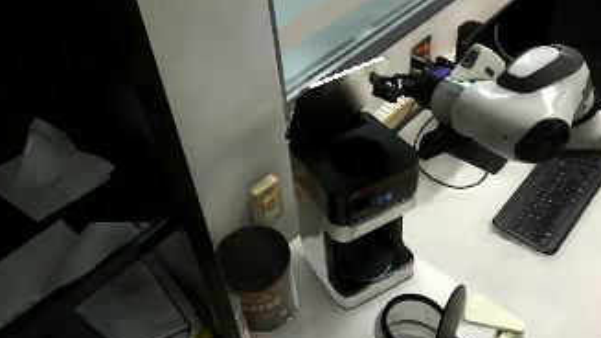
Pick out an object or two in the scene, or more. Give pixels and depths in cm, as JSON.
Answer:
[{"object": "coffee maker", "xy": [346, 151], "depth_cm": 105.7}, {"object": "crumpled grey paper", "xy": [43, 164], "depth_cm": 63.4}]

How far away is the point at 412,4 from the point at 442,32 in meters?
0.245

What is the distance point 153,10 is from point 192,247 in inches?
16.10

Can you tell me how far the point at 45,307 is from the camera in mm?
507

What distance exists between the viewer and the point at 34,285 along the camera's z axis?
1.721ft

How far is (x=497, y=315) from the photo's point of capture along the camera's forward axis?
112.8 centimetres

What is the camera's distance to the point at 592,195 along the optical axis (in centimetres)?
151.0

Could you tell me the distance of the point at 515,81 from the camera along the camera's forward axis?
714 millimetres

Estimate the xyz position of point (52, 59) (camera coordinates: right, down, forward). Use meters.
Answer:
(-0.360, -0.158, 0.674)

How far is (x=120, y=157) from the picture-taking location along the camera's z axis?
2.192ft

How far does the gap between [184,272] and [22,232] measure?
297 millimetres

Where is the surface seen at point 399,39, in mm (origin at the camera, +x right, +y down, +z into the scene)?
(299, -411, 1578)

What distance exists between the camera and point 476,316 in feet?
3.699

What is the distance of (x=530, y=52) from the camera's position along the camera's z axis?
73.6cm
